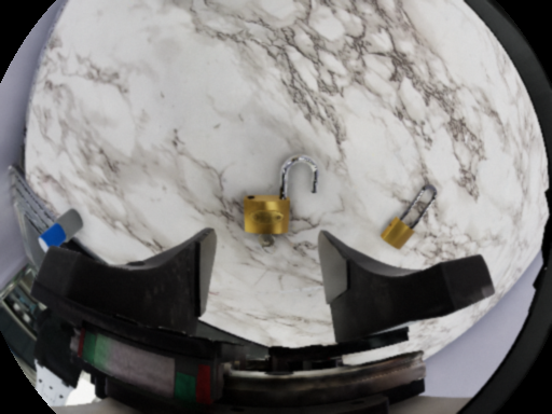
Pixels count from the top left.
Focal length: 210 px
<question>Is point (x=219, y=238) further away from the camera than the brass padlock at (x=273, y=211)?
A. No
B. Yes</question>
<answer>B</answer>
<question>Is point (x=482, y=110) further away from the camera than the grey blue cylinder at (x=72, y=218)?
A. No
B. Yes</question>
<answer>A</answer>
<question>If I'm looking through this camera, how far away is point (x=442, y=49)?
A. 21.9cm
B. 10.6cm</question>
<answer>B</answer>
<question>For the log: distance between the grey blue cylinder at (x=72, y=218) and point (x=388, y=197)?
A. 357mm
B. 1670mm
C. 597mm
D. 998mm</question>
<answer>A</answer>
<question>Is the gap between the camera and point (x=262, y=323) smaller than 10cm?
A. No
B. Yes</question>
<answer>A</answer>
